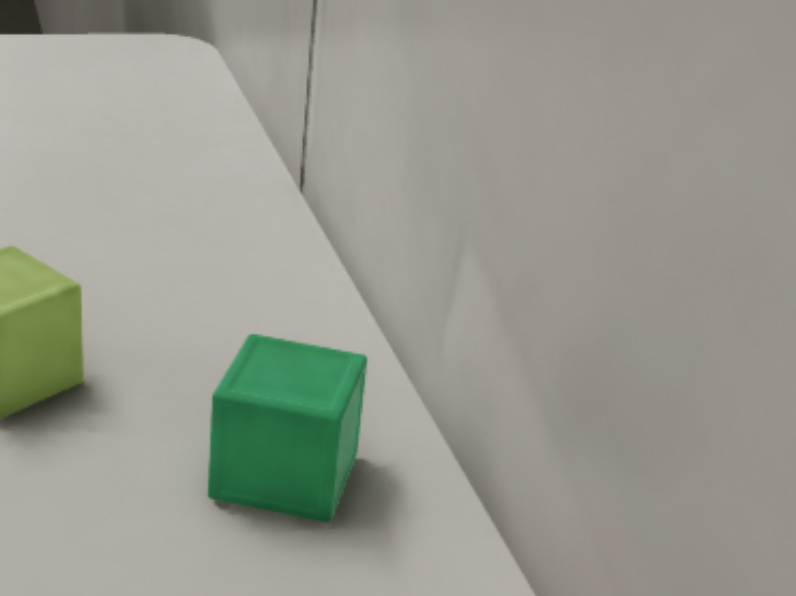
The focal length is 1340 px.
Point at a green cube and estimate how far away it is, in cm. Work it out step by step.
Pixel: (292, 444)
Endpoints: (268, 510), (300, 343)
Size in the image = sqrt((300 - 268)^2 + (510 - 343)^2) = 170 px
True size: about 7.4 cm
Depth = focal length * true size / size in the image = 1340 * 7.4 / 170 = 58.3 cm
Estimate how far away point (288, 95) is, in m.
0.894
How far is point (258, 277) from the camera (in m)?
0.759
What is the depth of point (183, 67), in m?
1.055
